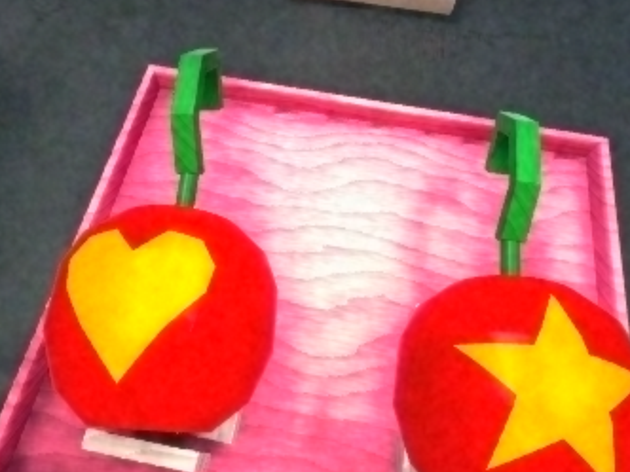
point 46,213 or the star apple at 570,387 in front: The star apple at 570,387.
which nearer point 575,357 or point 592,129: Point 575,357.
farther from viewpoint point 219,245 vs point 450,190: Point 450,190.
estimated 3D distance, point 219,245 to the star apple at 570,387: 6.4cm.
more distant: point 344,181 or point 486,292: Point 344,181.
